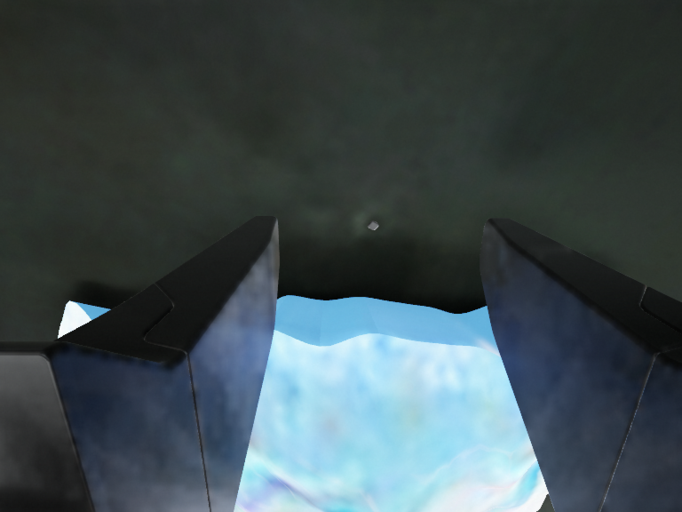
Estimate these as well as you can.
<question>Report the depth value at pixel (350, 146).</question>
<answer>12.0 cm</answer>
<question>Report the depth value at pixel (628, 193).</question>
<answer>13.0 cm</answer>
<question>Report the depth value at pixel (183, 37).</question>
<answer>10.5 cm</answer>
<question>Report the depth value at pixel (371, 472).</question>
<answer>12.6 cm</answer>
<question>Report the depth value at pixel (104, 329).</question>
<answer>6.4 cm</answer>
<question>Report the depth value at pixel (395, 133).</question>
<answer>11.9 cm</answer>
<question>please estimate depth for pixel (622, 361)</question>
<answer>6.7 cm</answer>
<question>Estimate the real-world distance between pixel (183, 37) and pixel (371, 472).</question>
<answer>9.2 cm</answer>
